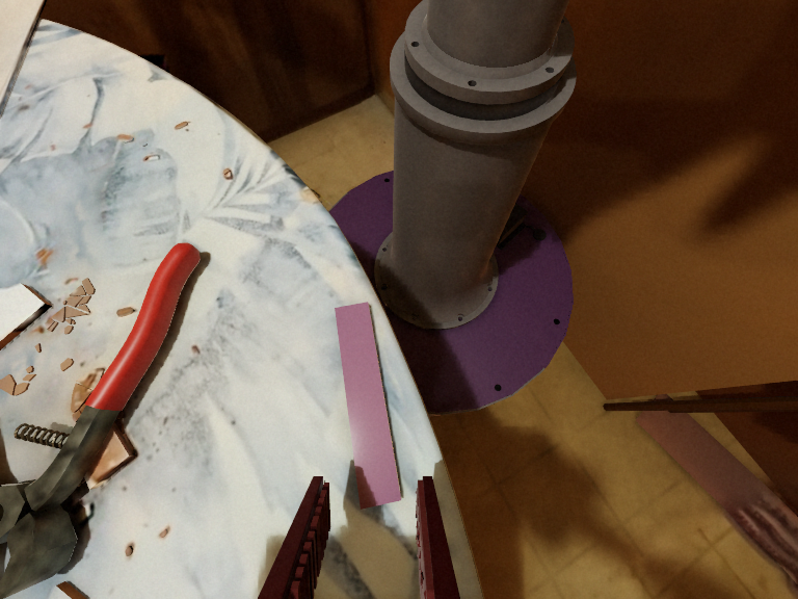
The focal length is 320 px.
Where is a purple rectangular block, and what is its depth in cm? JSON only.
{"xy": [366, 406], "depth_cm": 16.8}
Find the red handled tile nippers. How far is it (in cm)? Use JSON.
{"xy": [22, 517], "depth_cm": 14.2}
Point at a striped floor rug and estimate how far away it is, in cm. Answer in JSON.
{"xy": [721, 483], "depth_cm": 77.7}
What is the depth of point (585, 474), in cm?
80.5
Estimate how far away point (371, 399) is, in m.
0.17
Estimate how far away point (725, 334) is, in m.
0.51
